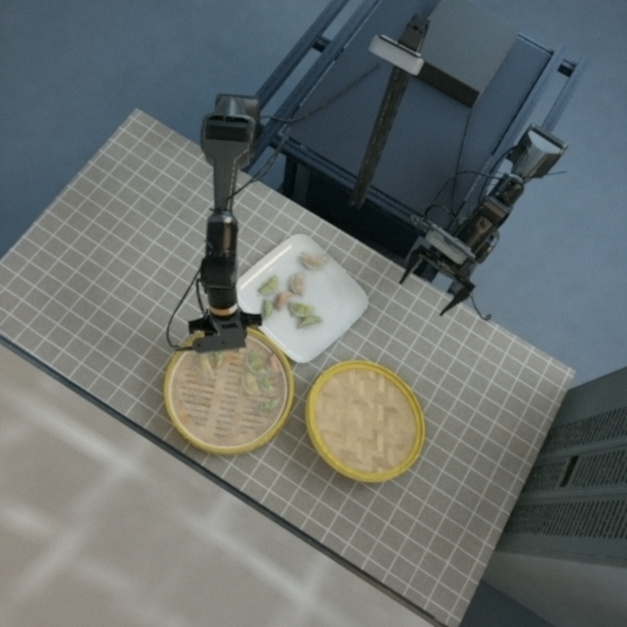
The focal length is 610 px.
[request] Tell me how far into the scene the bamboo steamer basket at pixel 171,367 sits, measured from the camera. [m] Digits only.
[reply] 1.27
[request] Tell me how far into the scene point 484,478 sits, measured from the camera. [m] Digits only.
[reply] 1.34
[request] Tell me how far into the scene point 475,444 sits, measured from the camera. [m] Digits only.
[reply] 1.36
